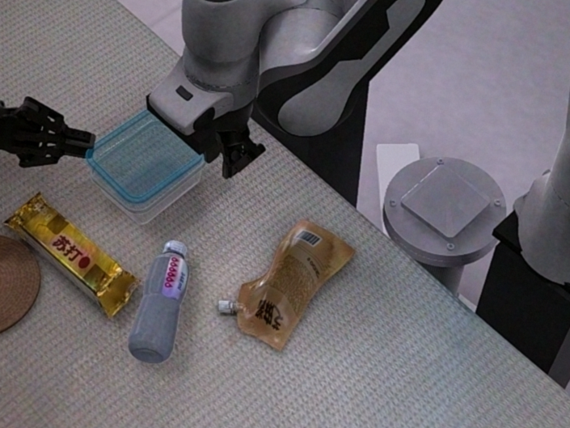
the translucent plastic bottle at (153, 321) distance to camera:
1.28 m.
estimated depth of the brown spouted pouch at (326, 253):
1.39 m.
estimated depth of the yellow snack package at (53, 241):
1.37 m.
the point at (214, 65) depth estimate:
1.10 m.
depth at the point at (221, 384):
1.30 m.
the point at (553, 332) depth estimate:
1.45 m.
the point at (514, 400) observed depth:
1.29 m.
